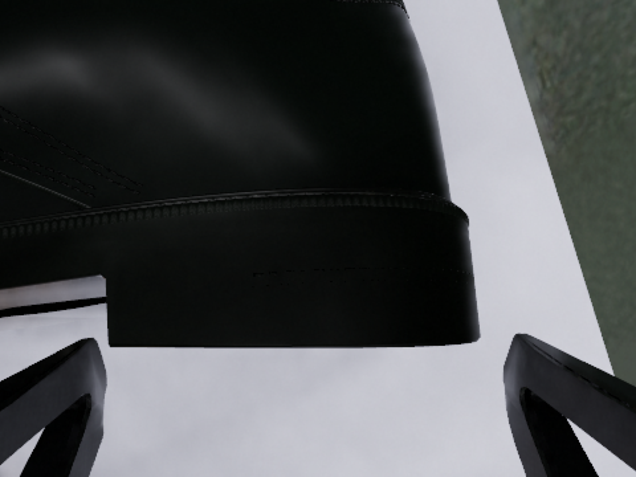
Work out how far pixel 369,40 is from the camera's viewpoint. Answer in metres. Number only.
0.095
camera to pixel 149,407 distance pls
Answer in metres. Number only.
0.188
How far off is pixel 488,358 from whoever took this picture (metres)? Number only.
0.203
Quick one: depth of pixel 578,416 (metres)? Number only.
0.075
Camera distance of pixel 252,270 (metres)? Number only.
0.073
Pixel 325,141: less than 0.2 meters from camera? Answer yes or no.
yes
